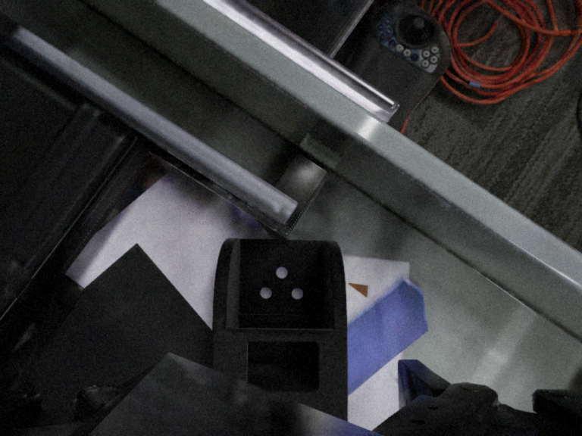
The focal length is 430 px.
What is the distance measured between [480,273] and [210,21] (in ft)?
0.492

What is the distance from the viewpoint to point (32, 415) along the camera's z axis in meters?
0.098

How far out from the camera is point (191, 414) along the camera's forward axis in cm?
2.6

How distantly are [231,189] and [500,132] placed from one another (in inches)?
35.84

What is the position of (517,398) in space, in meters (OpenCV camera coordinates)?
(0.098, 0.078, 0.186)

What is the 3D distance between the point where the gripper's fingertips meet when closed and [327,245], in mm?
53

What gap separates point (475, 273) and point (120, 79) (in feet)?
0.597

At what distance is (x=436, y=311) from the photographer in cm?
18.8

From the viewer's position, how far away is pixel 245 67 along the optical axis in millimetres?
142

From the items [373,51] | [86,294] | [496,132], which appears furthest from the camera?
[496,132]

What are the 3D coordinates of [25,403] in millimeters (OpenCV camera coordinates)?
(-60, 42, 97)

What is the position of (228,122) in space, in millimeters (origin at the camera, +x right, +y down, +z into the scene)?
(-28, -43, 195)

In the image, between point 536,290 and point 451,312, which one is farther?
point 451,312

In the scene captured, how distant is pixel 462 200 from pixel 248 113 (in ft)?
0.336

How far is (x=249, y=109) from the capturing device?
187 millimetres

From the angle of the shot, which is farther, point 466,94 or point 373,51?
point 466,94

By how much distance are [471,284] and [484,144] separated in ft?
2.686

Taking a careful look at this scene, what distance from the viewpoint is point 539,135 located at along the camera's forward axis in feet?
3.011

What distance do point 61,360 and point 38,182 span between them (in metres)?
0.078

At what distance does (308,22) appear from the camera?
19.67 inches

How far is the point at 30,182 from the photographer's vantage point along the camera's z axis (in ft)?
0.508

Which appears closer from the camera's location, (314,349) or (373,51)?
(314,349)

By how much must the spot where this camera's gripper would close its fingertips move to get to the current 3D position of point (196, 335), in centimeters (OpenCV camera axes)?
(-3.9, -1.1, 2.4)

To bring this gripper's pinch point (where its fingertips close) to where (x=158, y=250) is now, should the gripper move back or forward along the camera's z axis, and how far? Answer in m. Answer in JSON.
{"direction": "forward", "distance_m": 0.026}

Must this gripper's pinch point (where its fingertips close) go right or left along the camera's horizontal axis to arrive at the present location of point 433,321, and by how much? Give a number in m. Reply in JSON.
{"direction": "right", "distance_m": 0.063}

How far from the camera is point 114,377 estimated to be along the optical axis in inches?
7.15

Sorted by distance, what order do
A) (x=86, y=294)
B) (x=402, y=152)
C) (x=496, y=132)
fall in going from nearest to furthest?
1. (x=402, y=152)
2. (x=86, y=294)
3. (x=496, y=132)
